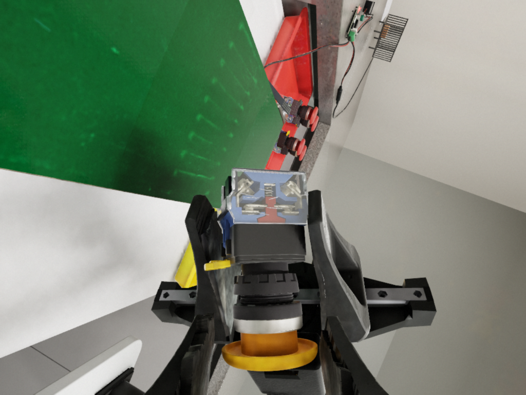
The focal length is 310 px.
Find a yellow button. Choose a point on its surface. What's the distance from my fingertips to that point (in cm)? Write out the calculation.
Where the fingertips would meet: pixel (263, 325), depth ≈ 13.2 cm
Yellow button: pixel (255, 204), depth ≈ 12.1 cm
Forward = object depth − fingertip depth = 12.1 − 13.2 = -1.1 cm
Right of the fingertips ≈ -0.3 cm
Down from the fingertips ≈ -5.2 cm
Distance = √(forward² + right² + down²) = √((-1.1)² + (-0.3)² + (-5.2)²) = 5.3 cm
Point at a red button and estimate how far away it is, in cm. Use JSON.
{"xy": [296, 104], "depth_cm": 64.6}
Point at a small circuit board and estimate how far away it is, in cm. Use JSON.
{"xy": [350, 30], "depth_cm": 49.7}
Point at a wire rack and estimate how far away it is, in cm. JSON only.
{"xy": [387, 18], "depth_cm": 97.0}
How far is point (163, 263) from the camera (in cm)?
43.3
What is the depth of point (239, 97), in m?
0.28
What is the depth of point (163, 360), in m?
0.92
